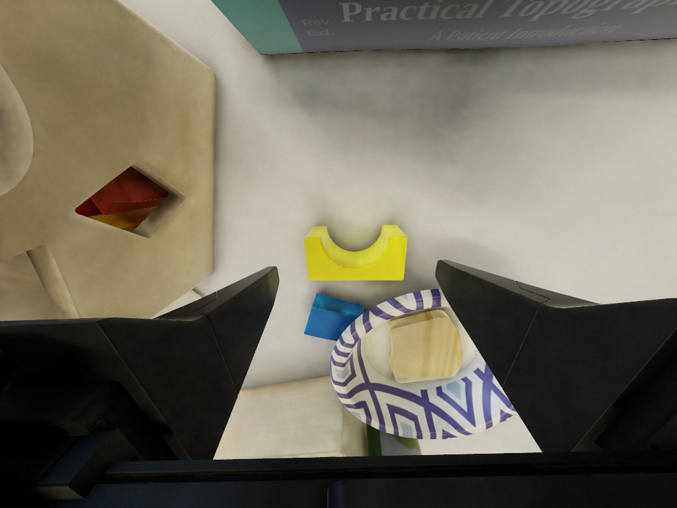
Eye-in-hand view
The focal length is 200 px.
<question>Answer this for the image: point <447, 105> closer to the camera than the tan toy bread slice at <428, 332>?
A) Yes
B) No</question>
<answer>A)</answer>
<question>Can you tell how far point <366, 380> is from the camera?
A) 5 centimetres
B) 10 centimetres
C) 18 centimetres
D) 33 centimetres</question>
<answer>C)</answer>
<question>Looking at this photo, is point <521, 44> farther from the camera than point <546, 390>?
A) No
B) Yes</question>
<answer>B)</answer>
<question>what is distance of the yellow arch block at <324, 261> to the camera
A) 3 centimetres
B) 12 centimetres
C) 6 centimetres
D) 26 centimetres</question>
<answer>B)</answer>
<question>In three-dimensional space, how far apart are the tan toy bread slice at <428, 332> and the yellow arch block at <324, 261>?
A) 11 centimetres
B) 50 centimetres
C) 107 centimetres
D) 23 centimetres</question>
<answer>A)</answer>
